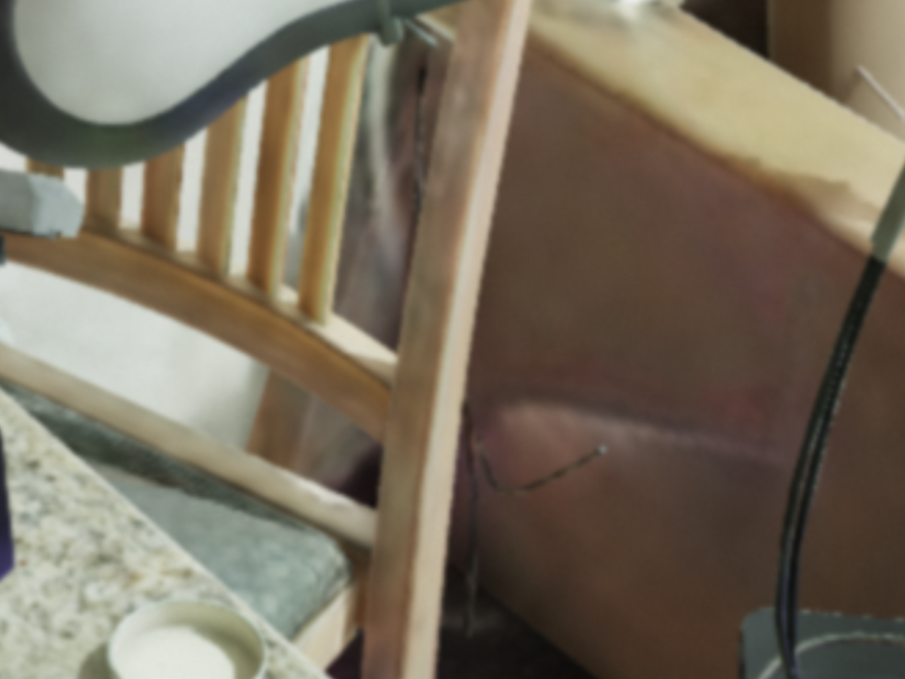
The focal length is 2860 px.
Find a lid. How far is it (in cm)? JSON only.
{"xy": [197, 674], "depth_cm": 134.2}
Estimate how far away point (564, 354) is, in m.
2.435
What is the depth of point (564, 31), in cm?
231.8
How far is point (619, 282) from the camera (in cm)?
234.3
